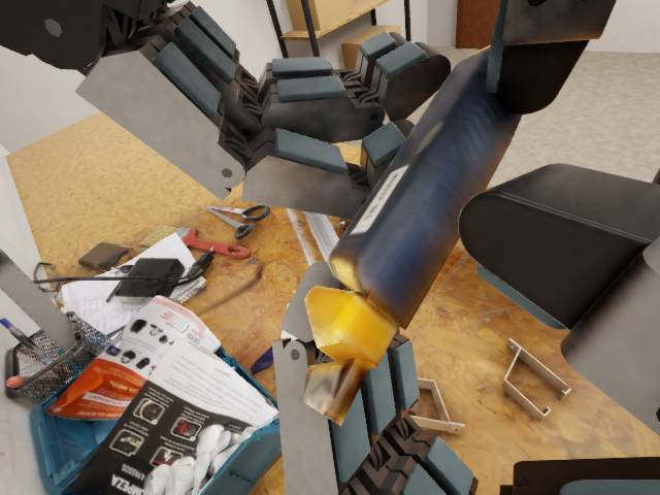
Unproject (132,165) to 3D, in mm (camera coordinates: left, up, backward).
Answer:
(560, 233, -908)

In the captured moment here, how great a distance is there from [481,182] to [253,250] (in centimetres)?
49.1

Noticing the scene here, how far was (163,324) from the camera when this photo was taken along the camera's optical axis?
15.02 inches

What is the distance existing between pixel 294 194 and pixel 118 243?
0.667m

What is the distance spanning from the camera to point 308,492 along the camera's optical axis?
0.109 meters

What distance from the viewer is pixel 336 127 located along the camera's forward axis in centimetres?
14.8

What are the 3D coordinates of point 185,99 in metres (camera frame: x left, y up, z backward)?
(0.047, 0.048, -0.103)

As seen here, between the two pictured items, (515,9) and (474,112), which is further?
(474,112)

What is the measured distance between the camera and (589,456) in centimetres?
27.2

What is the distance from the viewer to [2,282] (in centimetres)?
36.6

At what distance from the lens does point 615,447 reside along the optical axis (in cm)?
27.3

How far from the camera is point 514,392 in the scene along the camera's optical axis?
1.003ft

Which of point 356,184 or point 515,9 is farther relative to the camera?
point 356,184

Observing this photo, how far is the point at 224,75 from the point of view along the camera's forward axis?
0.424 feet

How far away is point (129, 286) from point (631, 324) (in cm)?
57.7

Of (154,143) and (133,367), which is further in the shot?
(133,367)

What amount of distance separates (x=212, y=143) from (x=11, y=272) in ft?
1.373

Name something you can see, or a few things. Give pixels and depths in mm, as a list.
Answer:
- mesh pen holder [73,319]: 382 mm
- white plastic spoon [204,463]: 280 mm
- brown rectangular block [102,255]: 611 mm
- bent metal clip [450,428]: 297 mm
